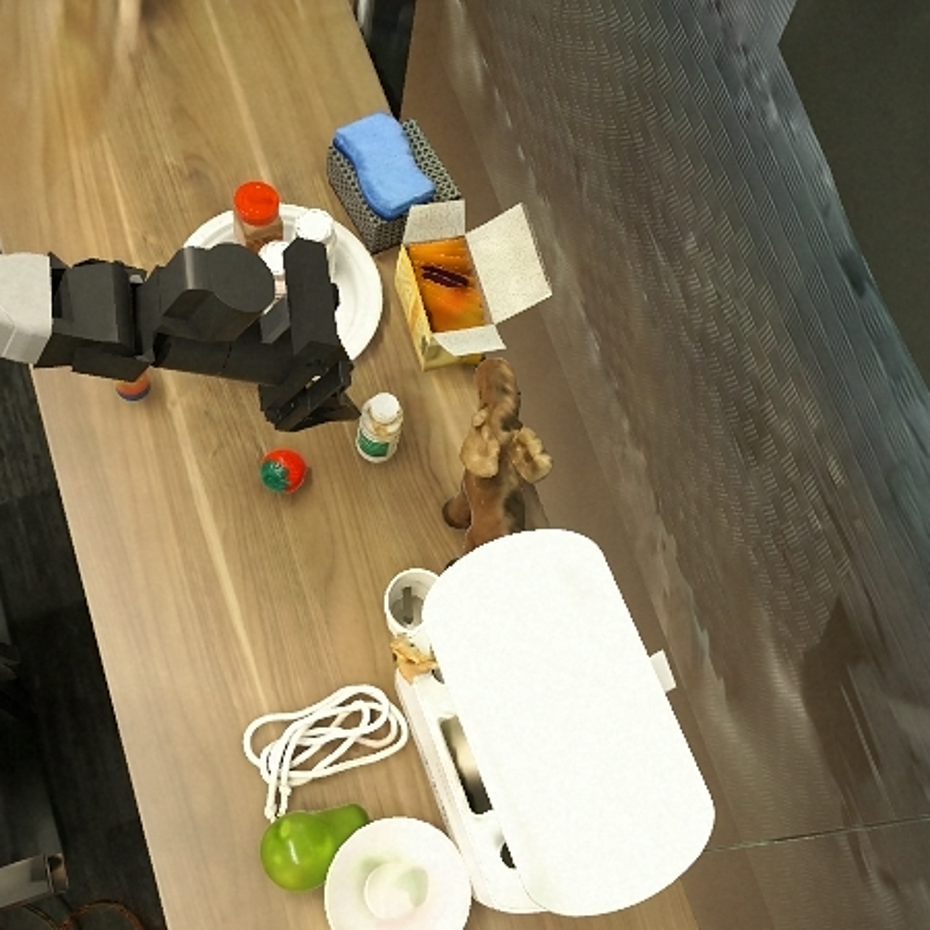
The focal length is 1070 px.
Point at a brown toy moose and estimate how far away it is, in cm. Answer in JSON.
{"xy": [494, 457], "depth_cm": 95.3}
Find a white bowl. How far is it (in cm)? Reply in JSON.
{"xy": [408, 893], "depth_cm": 95.2}
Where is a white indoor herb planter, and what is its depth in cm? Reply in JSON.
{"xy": [556, 711], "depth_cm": 72.1}
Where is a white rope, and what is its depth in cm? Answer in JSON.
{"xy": [296, 780], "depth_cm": 96.9}
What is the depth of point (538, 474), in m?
0.957
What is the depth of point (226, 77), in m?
1.233
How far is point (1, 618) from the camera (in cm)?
200.2
